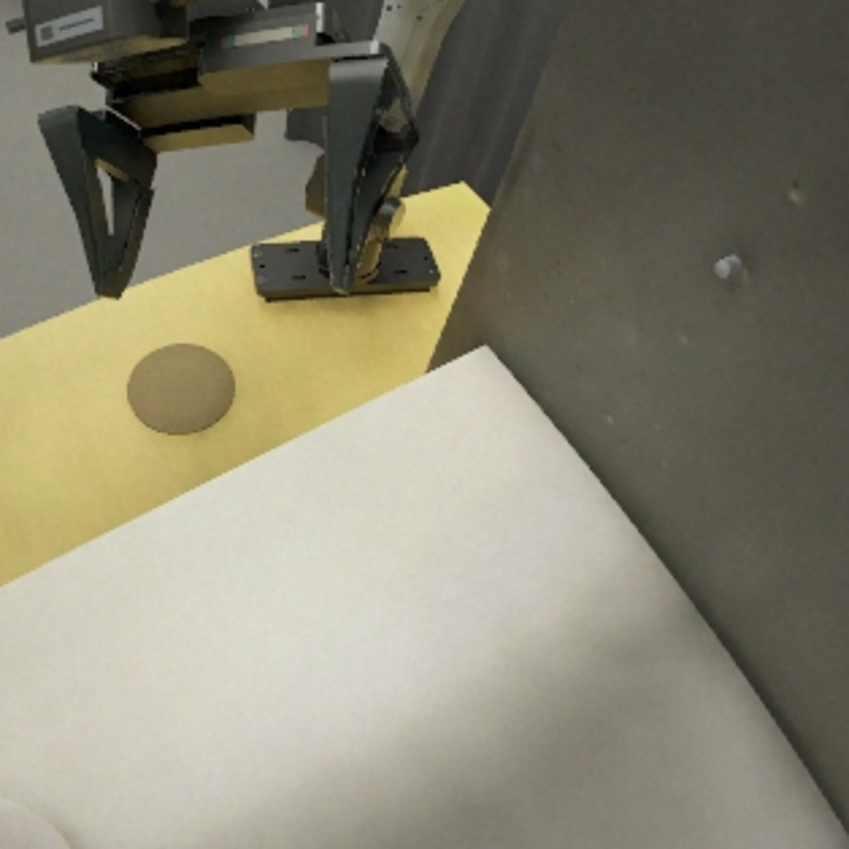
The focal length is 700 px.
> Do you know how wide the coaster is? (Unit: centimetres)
Approx. 10 centimetres
